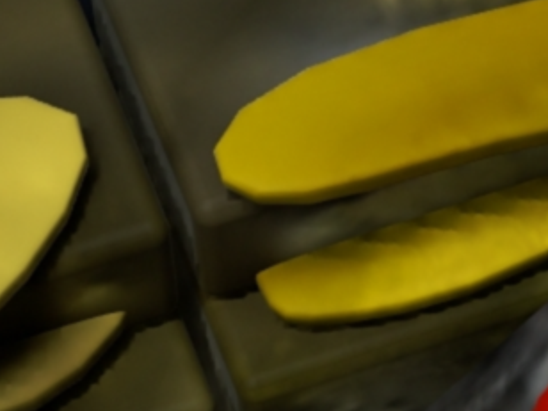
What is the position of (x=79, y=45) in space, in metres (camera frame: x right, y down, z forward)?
(-0.036, -0.029, 0.552)

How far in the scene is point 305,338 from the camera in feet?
1.80

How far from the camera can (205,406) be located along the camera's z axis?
54.3cm

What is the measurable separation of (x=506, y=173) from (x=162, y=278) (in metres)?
0.07

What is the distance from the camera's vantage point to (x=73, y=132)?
53.1 cm

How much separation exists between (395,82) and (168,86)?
0.04m

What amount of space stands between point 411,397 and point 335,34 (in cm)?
7.0

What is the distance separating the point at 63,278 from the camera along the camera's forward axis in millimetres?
528

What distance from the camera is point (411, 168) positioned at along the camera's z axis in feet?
1.72

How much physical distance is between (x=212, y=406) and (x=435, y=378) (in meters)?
0.04

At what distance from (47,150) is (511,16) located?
86 millimetres

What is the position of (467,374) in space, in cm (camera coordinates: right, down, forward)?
(3.5, 3.0, 54.3)

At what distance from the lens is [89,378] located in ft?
1.79

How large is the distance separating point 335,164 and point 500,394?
5.0 cm

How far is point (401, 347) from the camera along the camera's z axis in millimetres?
549

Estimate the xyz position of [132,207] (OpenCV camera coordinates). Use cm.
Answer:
(-2.5, 0.0, 53.1)

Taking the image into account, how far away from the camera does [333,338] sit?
1.799 ft

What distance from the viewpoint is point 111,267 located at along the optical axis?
1.742ft
